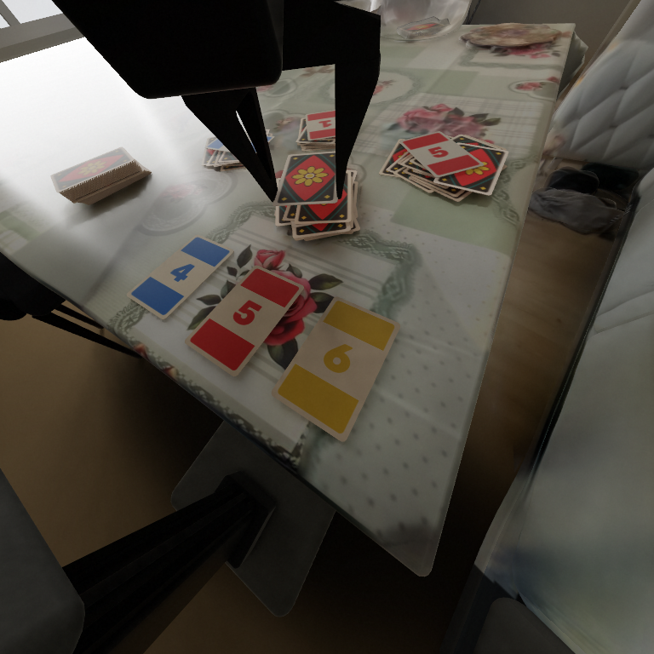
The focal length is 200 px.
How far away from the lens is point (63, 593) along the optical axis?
0.382 feet

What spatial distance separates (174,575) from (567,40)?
43.48 inches

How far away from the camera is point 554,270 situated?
1.10 m

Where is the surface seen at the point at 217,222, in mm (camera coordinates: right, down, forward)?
(-116, -111, 215)

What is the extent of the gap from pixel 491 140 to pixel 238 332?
1.189ft

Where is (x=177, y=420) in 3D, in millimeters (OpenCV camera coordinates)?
(-672, 419, 907)

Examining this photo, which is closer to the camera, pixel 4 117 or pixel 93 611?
pixel 93 611

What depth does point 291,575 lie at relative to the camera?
0.53 metres

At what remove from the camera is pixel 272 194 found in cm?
16.4

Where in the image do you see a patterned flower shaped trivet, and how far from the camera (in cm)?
(514, 42), 38.2 cm

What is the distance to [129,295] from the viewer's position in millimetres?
176

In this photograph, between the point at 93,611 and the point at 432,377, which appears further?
the point at 93,611

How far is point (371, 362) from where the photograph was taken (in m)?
0.13

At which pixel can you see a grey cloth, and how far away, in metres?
(553, 206), 1.210 metres

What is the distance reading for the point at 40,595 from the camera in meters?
0.11

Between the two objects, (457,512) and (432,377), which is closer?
(432,377)

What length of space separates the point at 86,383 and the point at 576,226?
113.09 inches

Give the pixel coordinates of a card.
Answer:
[366, 338]

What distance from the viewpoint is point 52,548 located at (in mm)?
739

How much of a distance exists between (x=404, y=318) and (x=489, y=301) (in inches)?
2.49
